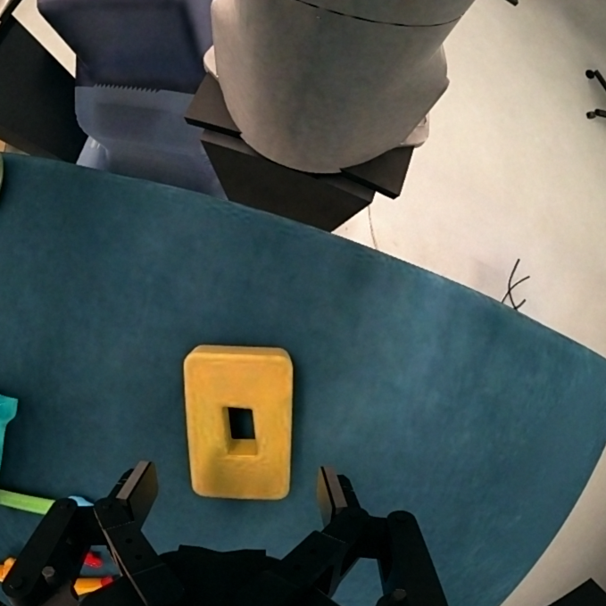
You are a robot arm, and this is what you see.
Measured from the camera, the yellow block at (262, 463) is 21.5 cm away.
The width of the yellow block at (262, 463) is 7.1 cm.
